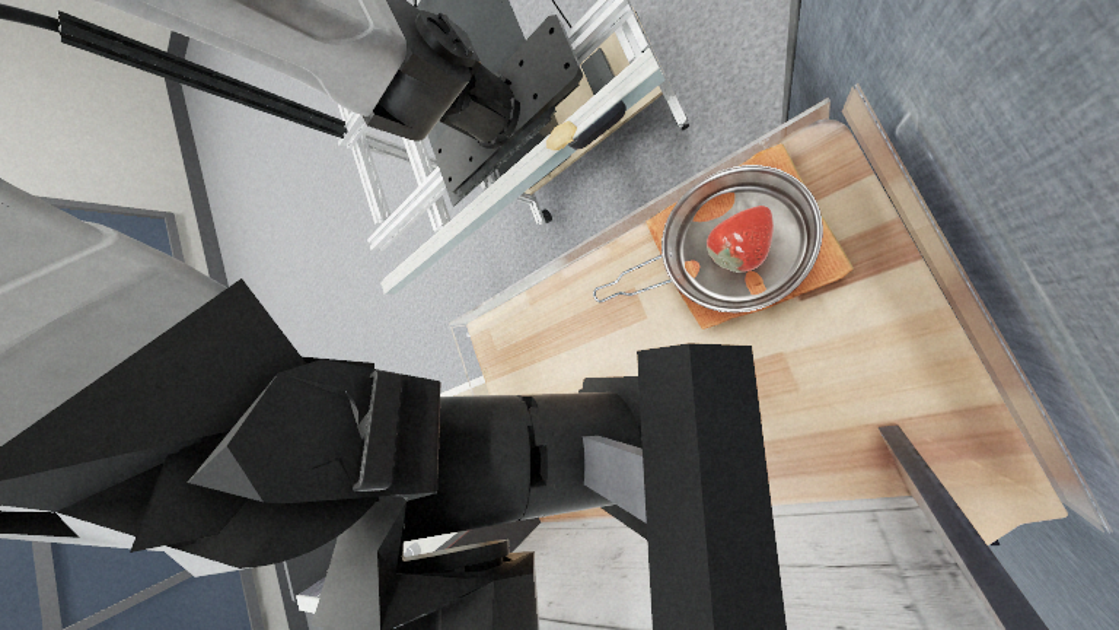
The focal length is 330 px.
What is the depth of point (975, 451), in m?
0.201
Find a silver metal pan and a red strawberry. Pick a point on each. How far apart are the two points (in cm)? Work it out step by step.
Silver metal pan: at (794, 254), depth ≈ 23.4 cm
Red strawberry: at (742, 229), depth ≈ 21.6 cm
Gap across the image ≈ 4.8 cm
Depth gap = 23.4 − 21.6 = 1.8 cm
Distance = √(gap across the image² + depth gap²) = √(4.8² + 1.8²) = 5.1 cm
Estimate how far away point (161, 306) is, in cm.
7.8
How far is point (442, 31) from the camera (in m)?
0.253
